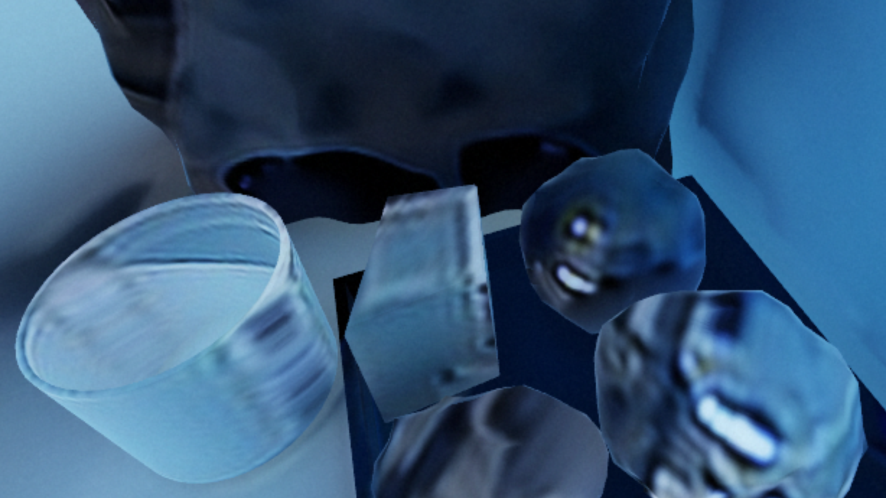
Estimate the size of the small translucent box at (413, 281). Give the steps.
Real size ≈ 5.5 cm
Edges: (402, 195), (430, 404)
Apparent size = √((430 − 402)² + (404 − 195)²) = 211 px
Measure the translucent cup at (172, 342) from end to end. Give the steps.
Real size ≈ 7.8 cm
Edges: (118, 222), (234, 477)
Apparent size = √((234 − 118)² + (477 − 222)²) = 280 px
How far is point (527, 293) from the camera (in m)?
0.175
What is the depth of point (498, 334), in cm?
16.6
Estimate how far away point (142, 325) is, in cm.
17.3
